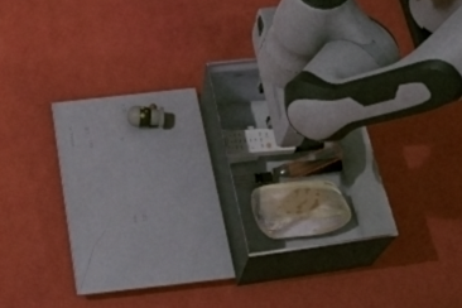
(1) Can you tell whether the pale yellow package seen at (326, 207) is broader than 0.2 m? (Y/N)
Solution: N.
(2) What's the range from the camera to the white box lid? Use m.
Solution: It's about 1.4 m away.
